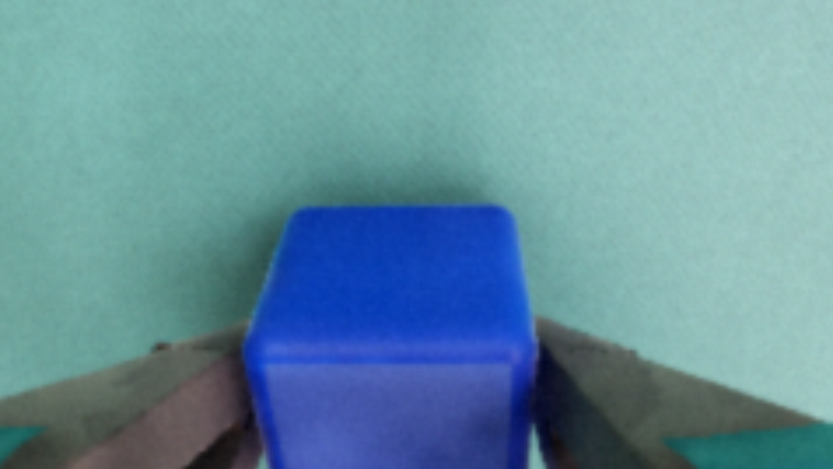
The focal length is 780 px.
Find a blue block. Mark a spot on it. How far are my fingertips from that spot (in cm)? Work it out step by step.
Where the fingertips would meet: pixel (402, 340), depth ≈ 13.3 cm
Blue block: pixel (362, 376), depth ≈ 10.0 cm
Forward = object depth − fingertip depth = 10.0 − 13.3 = -3.3 cm
Right of the fingertips ≈ -0.3 cm
Down from the fingertips ≈ 0.1 cm
Distance = √(forward² + right² + down²) = √((-3.3)² + (-0.3)² + 0.1²) = 3.3 cm
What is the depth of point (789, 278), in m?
0.14
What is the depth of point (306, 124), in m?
0.13
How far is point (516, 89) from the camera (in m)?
0.13
